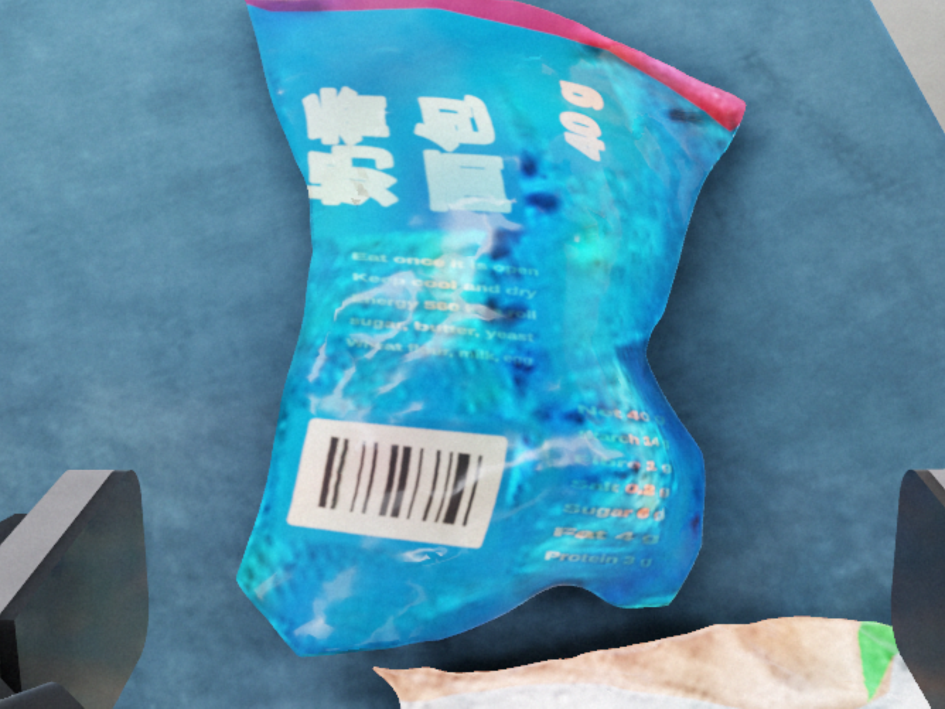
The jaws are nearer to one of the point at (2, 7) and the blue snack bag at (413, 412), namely the blue snack bag at (413, 412).
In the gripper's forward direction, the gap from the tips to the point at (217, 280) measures 17.2 cm.
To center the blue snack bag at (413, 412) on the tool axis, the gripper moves 2.1 cm left and 2.4 cm down.
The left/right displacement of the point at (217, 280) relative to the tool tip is 7.3 cm left.
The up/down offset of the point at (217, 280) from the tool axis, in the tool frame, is 1.1 cm down.
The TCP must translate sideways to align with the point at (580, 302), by 1.4 cm right.
